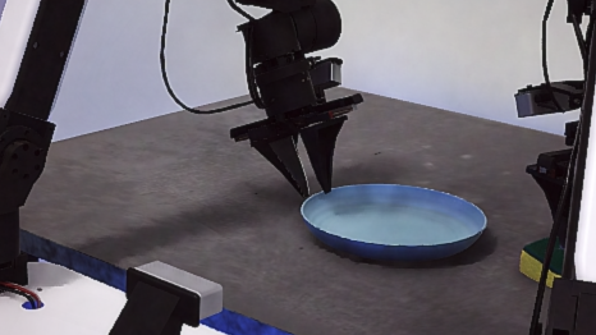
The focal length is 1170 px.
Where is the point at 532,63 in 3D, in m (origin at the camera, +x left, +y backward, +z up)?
(-0.338, -1.680, 0.150)

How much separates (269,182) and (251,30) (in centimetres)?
23.1

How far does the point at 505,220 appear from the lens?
4.309 ft

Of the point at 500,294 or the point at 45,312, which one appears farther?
the point at 500,294

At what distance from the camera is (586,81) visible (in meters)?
0.770

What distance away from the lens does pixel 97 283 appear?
1.101 metres

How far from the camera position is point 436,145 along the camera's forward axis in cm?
159.6

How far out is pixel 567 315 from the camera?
68.3cm

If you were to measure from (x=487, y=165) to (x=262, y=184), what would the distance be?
311mm

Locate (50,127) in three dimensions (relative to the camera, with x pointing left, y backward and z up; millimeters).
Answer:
(225, -1062, 37)

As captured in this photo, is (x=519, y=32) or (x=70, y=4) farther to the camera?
(x=519, y=32)

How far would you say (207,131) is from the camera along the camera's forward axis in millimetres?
1618

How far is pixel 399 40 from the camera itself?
1.816 meters

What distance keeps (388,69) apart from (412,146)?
0.286 m

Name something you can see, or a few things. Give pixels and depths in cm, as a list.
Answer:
- blue plate [441,215]: 130.1 cm

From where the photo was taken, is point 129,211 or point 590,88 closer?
point 590,88

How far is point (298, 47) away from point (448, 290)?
0.325 metres

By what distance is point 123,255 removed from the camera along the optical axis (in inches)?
46.08
